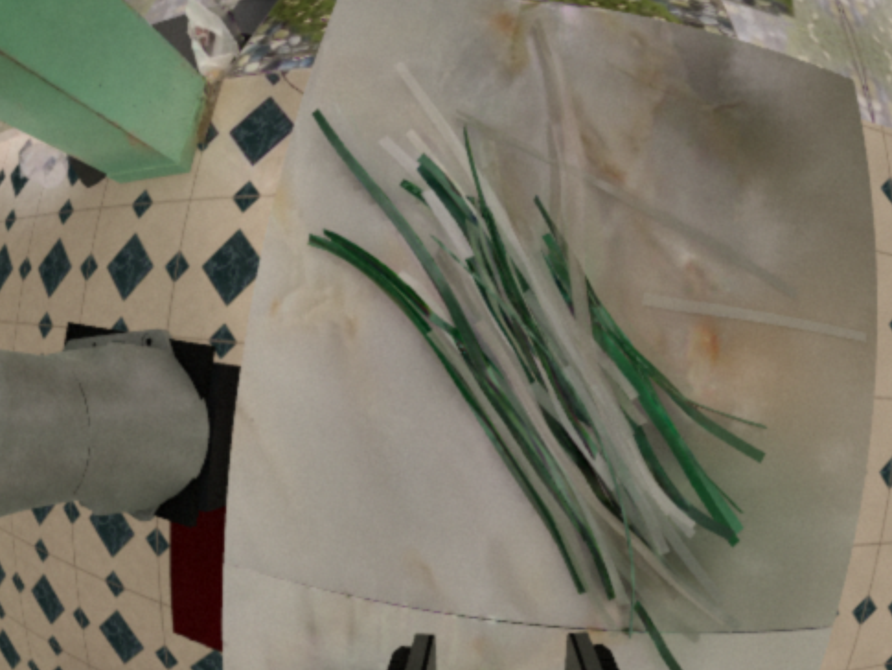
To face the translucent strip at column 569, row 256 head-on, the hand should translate 6.0 cm to the right and 18.5 cm up.
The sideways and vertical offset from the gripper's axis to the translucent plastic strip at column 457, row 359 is 2.8 cm to the left and 10.4 cm up.
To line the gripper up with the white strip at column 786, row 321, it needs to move 26.6 cm to the right.
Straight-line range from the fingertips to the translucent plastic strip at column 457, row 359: 26.4 cm.
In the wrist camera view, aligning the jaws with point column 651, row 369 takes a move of 13.0 cm to the right and 9.6 cm up.
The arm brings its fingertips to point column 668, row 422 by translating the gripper 14.6 cm to the right, 5.2 cm up and 24.8 cm forward.
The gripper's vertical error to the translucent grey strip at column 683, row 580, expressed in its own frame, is 8.1 cm down.
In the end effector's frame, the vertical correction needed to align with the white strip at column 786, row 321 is 13.9 cm up.
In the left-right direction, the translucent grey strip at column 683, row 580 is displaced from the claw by 16.0 cm to the right.
